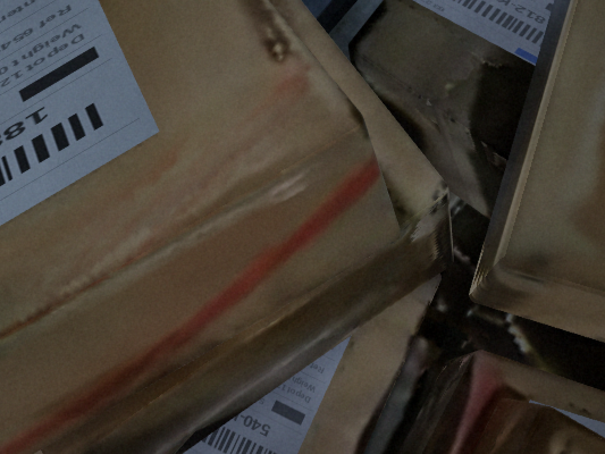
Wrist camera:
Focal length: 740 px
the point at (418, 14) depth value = 358 mm
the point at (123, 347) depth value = 191 mm
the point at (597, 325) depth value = 221 mm
